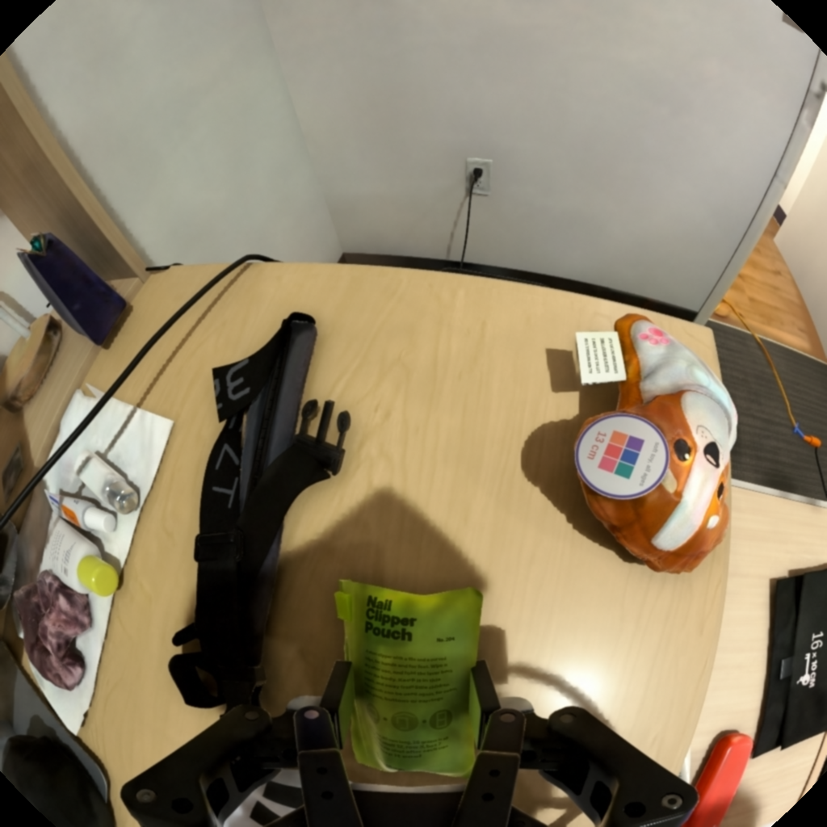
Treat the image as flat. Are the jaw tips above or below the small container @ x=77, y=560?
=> below
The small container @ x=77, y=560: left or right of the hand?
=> left
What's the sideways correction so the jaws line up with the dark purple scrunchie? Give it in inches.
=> left 10.4
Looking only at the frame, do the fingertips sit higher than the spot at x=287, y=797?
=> yes
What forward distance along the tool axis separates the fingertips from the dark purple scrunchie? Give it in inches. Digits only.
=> 1.1
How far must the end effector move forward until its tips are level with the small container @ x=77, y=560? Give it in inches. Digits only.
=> 1.4
